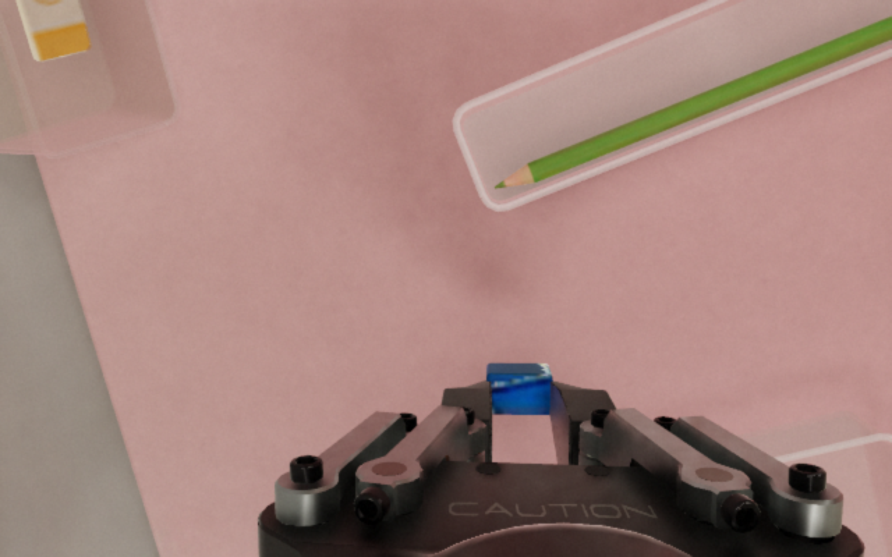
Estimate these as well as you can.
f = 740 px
Do we move right or left to line up with the green pencil seen at (x=799, y=60)?

right

If the hand keeps moving straight where it points, how far until the fingertips are level with the green pencil seen at (x=799, y=60)? Measure in cm.

3.3 cm

wrist cam: the green pencil seen at (x=799, y=60) above or below the jaws' center line, how far
Measure in cm.

up 10.4 cm

